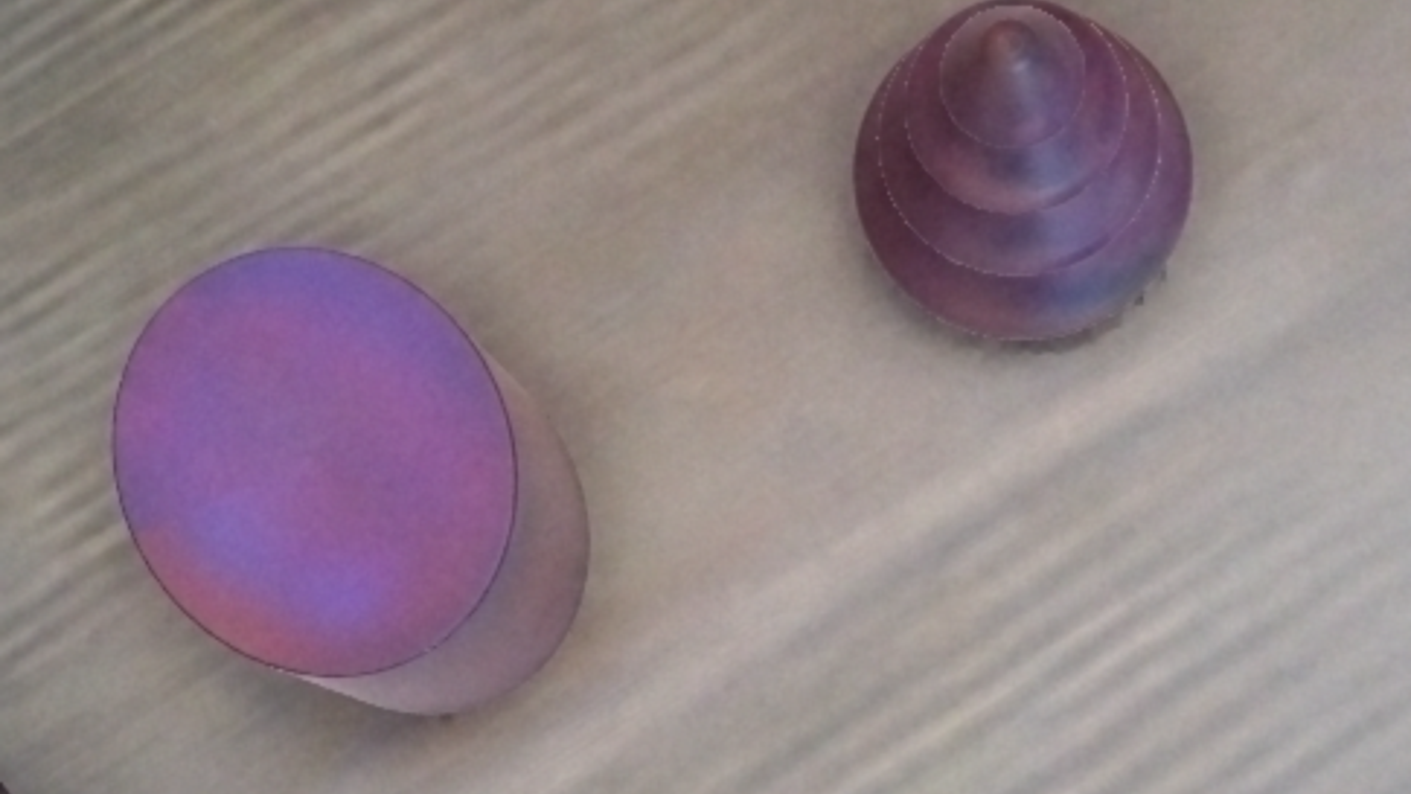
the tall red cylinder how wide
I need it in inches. about 1.4 inches
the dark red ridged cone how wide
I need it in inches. about 1.4 inches
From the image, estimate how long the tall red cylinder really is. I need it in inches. about 2.1 inches
